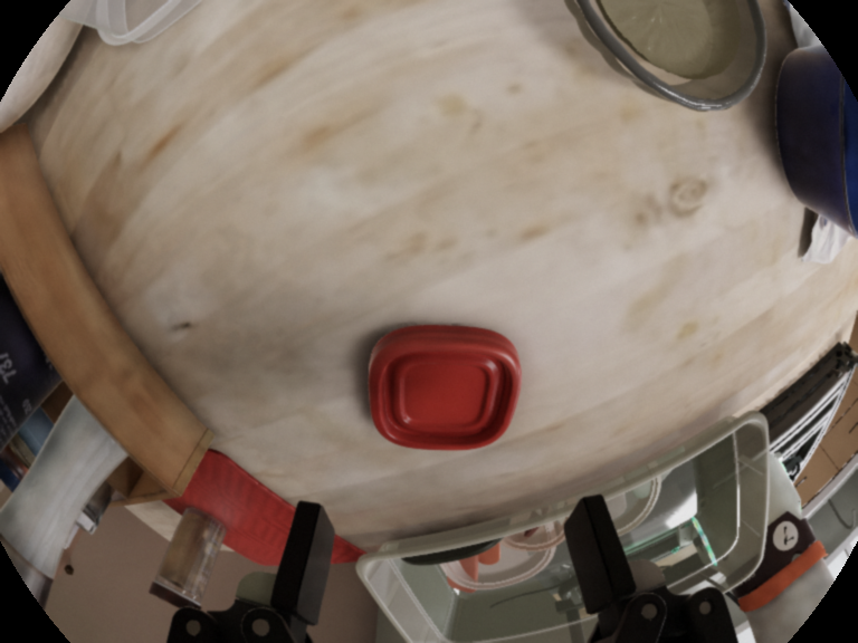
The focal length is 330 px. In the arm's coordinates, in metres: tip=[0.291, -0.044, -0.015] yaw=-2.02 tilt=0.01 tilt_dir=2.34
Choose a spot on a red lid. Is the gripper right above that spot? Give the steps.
Red lid: pixel (466, 395)
Where the gripper would land: (447, 396)
Offset right in the image ≈ 0.009 m
Offset up in the image ≈ 0.000 m
Image right, in the arm's axes = (cos(yaw), sin(yaw)) = (cos(-2.02), sin(-2.02)) = (-0.434, -0.901)
Image up, in the arm's axes = (-sin(yaw), cos(yaw)) = (0.901, -0.434)
Move = offset right × image right + offset up × image up = 0.009 × (-0.434, -0.901) + 0.000 × (0.901, -0.434) = (-0.004, -0.008) m
New position = tip + move = (0.291, -0.044) + (-0.004, -0.008) = (0.287, -0.052) m
Length of the move = √((-0.004)² + (-0.008)²) = 0.009 m
Lined up (within 0.02 m)? 0.009 < 0.02, so yes
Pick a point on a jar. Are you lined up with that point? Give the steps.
Jar: pixel (197, 534)
Where the gripper would land: (447, 396)
Offset right in the image ≈ -0.222 m
Offset up in the image ≈ -0.173 m
Image right, in the arm's axes = (cos(yaw), sin(yaw)) = (cos(-2.02), sin(-2.02)) = (-0.434, -0.901)
Image up, in the arm's axes = (-sin(yaw), cos(yaw)) = (0.901, -0.434)
Move = offset right × image right + offset up × image up = -0.222 × (-0.434, -0.901) + (-0.173) × (0.901, -0.434) = (-0.060, 0.275) m
New position = tip + move = (0.291, -0.044) + (-0.060, 0.275) = (0.231, 0.231) m
Length of the move = √((-0.060)² + 0.275²) = 0.281 m
Lined up (within 0.02 m)? 0.281 ≥ 0.02, so no
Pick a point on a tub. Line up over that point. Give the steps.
Tub: pixel (649, 501)
Where the gripper would land: (447, 396)
Offset right in the image ≈ 0.214 m
Offset up in the image ≈ -0.178 m
Image right, in the arm's axes = (cos(yaw), sin(yaw)) = (cos(-2.02), sin(-2.02)) = (-0.434, -0.901)
Image up, in the arm's axes = (-sin(yaw), cos(yaw)) = (0.901, -0.434)
Move = offset right × image right + offset up × image up = 0.214 × (-0.434, -0.901) + (-0.178) × (0.901, -0.434) = (-0.253, -0.116) m
New position = tip + move = (0.291, -0.044) + (-0.253, -0.116) = (0.038, -0.160) m
Length of the move = √((-0.253)² + (-0.116)²) = 0.278 m
Lined up to begin with (within 0.02 m)? 0.278 ≥ 0.02, so no
